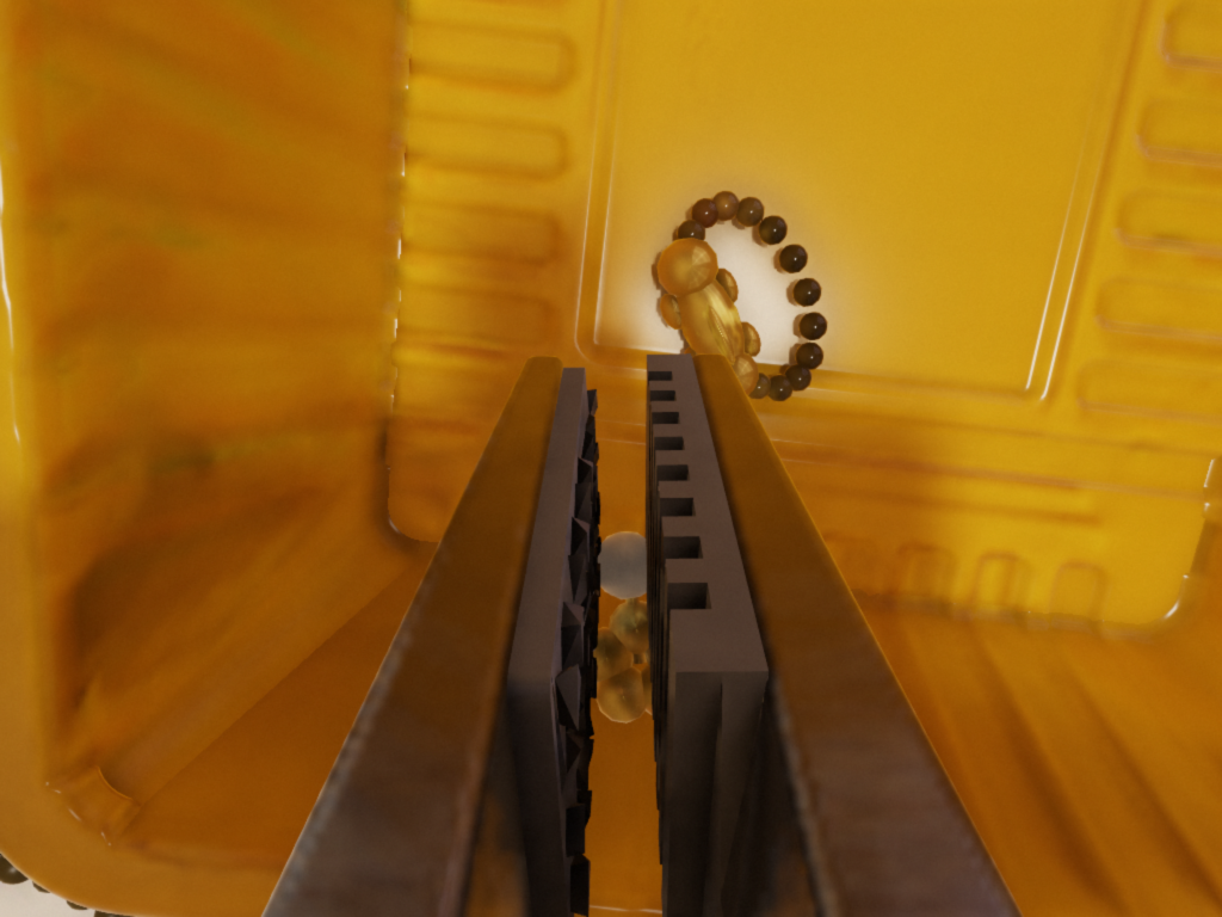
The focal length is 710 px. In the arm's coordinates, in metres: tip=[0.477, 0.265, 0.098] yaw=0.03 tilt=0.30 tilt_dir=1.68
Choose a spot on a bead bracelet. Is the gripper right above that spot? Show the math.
Bead bracelet: pixel (698, 300)
Going straight down, the gripper lands at: (633, 391)
Gap right in the image ~ 0.012 m
Gap up in the image ~ 0.017 m
Image right, in the arm's axes = (cos(yaw), sin(yaw)) = (cos(0.03), sin(0.03)) = (1.000, 0.030)
Image up, in the arm's axes = (-sin(yaw), cos(yaw)) = (-0.030, 1.000)
Move = gap right * image right + gap up * image up = 0.012 * (1.000, 0.030) + 0.017 * (-0.030, 1.000) = (0.011, 0.017) m
Goal = tip + move = (0.477, 0.265) + (0.011, 0.017) = (0.488, 0.282) m
Distance to move = sqrt(0.011**2 + 0.017**2) = 0.02025 m
Lined up (within 0.02 m)? 0.02025 >= 0.02, so no
